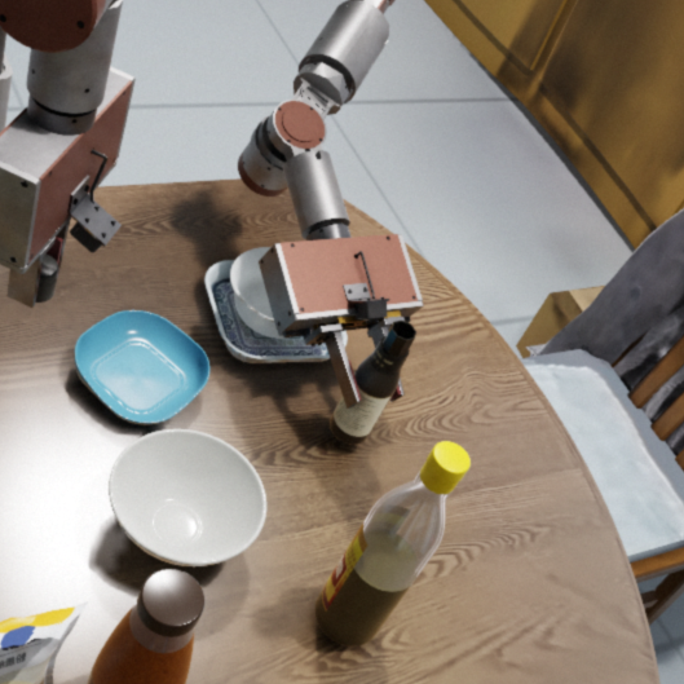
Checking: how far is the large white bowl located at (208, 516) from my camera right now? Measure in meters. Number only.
1.037
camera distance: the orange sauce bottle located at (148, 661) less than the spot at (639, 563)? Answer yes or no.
Yes.
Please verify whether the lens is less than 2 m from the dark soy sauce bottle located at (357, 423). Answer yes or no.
Yes.
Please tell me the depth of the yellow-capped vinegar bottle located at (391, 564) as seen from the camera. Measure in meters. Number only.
0.907
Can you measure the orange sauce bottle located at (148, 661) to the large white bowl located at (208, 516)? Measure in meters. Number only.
0.262
